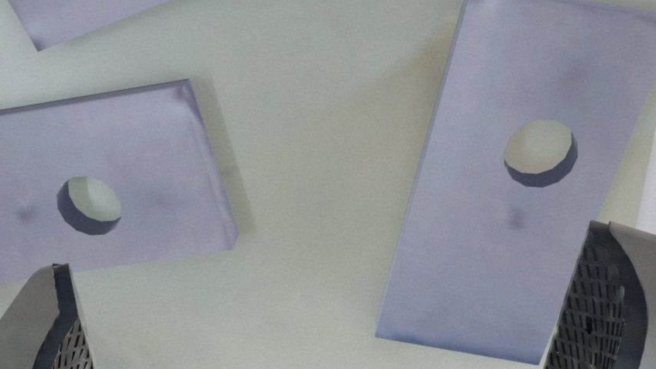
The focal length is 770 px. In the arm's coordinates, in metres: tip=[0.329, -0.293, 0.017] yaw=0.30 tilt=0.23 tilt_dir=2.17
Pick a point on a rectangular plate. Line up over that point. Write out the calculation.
Rectangular plate: pixel (508, 264)
Where the gripper would land: (349, 105)
Error right in the image ≈ 0.046 m
Error up in the image ≈ -0.041 m
Image right, in the arm's axes = (cos(yaw), sin(yaw)) = (cos(0.30), sin(0.30)) = (0.955, 0.296)
Image up, in the arm's axes = (-sin(yaw), cos(yaw)) = (-0.296, 0.955)
Move = error right × image right + error up × image up = 0.046 × (0.955, 0.296) + (-0.041) × (-0.296, 0.955) = (0.056, -0.026) m
New position = tip + move = (0.329, -0.293) + (0.056, -0.026) = (0.385, -0.319) m
Length of the move = √(0.056² + (-0.026)²) = 0.062 m
Lined up already (within 0.02 m)? 0.062 ≥ 0.02, so no
